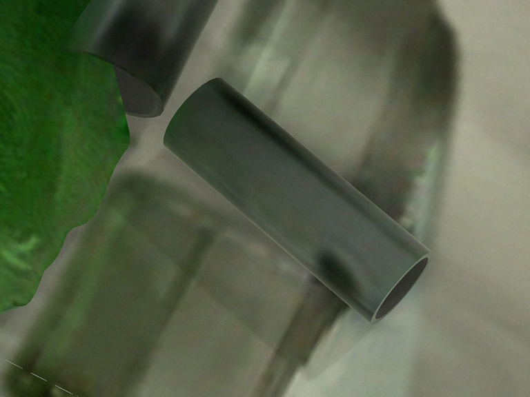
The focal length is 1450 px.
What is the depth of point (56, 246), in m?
0.406
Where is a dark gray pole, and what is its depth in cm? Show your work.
Position in the image: (378, 259)
Edges: (181, 105), (407, 293)
Span in pixels = √((407 − 181)² + (293 − 105)²) = 294 px
Real span ≈ 8.4 cm
Depth = focal length × real span / span in pixels = 1450 × 8.4 / 294 = 41.4 cm
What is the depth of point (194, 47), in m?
0.431
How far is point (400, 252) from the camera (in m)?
0.393
